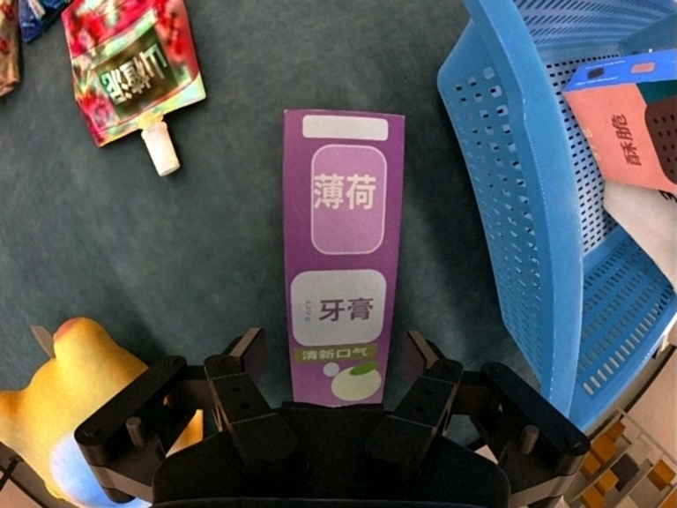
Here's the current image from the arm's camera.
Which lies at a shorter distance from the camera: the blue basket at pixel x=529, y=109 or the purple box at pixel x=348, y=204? the blue basket
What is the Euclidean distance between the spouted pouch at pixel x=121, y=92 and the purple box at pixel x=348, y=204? 14.0 centimeters
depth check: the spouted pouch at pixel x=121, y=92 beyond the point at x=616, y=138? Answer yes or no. no
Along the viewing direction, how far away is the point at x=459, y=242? 18.2 centimeters
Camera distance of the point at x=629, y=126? 11.8 centimeters
